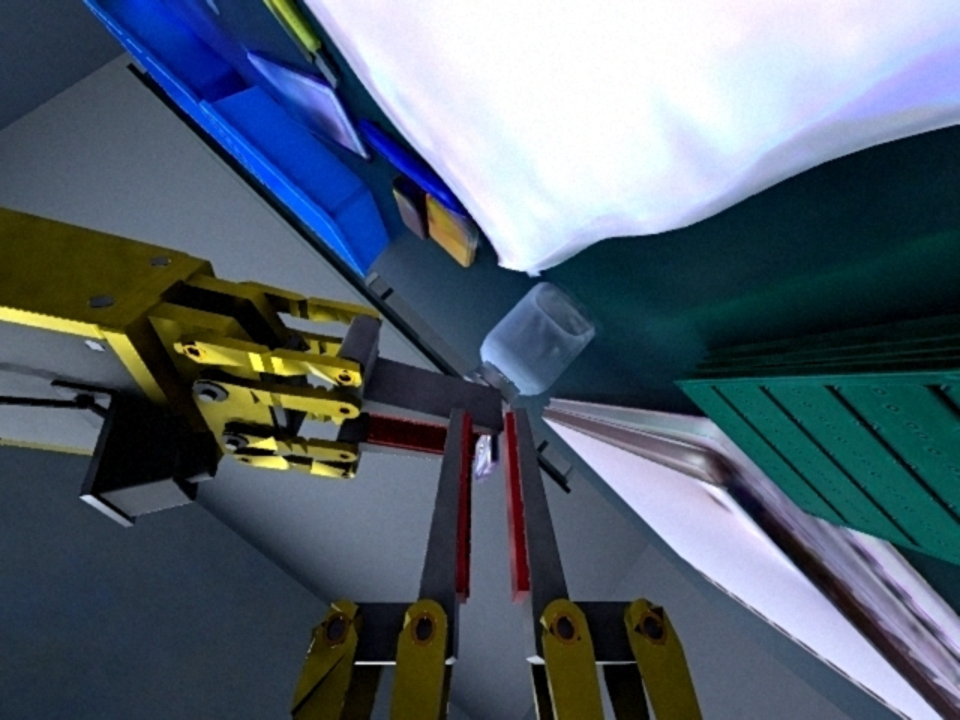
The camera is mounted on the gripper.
In the pointing direction, the distance still to close between the jaws and the blue bin at 314,173 is 390 mm.
Of the flat cover at 693,522 and pixel 740,75, the one with less distance to the fingertips is pixel 740,75.
Straight-line range from the fingertips to pixel 497,179: 127 mm.
Ignoring sideways offset, pixel 497,99 is ahead of the fingertips along the gripper's axis by 93 mm.
Lining my fingers up with the blue bin at 314,173 takes a sideways move of 218 mm to the left.
